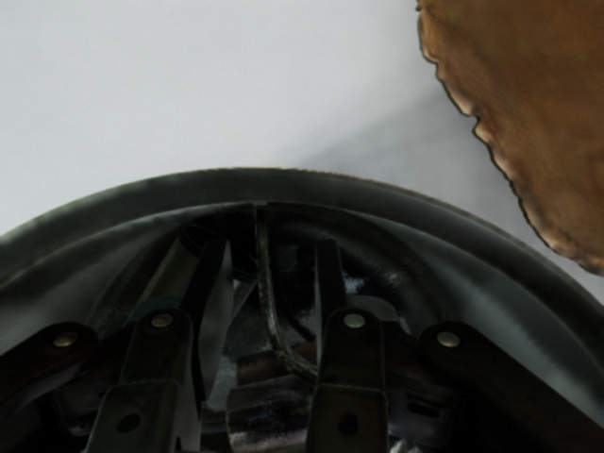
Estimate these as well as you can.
**Question:** Estimate how far the spot at (87, 27) sits to the left or right of the gripper tips.
**Answer:** Left: 2.9 inches.

**Question:** How far in front of the tool tip does the spot at (274, 48) sit along the gripper's pointing direction, ignoring sideways offset?
**Answer:** 2.7 inches.

**Question:** What offset, measured in the gripper's frame, separates the fingertips from the spot at (177, 163)?
**Answer:** Left: 1.6 inches, up: 0.6 inches, forward: 2.1 inches.

**Question:** Does the robot need to move its hand up or down, as its camera sees things, to point at the spot at (274, 48)?
**Answer:** Up.

